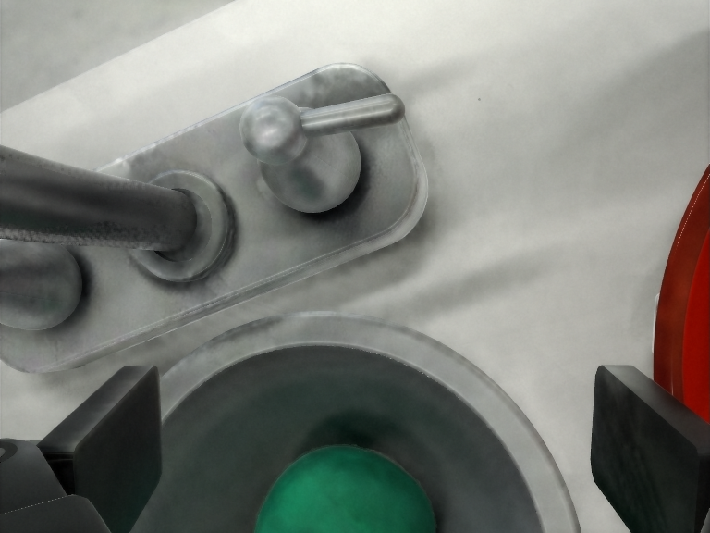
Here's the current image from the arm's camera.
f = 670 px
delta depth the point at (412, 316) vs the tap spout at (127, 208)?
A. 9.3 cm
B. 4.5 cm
B
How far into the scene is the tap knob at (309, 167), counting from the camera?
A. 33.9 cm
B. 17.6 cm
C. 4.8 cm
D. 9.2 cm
B
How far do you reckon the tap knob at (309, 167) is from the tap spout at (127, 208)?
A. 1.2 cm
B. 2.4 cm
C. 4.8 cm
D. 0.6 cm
C
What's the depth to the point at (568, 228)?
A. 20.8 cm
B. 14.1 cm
A
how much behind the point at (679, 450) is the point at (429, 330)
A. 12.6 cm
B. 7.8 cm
A
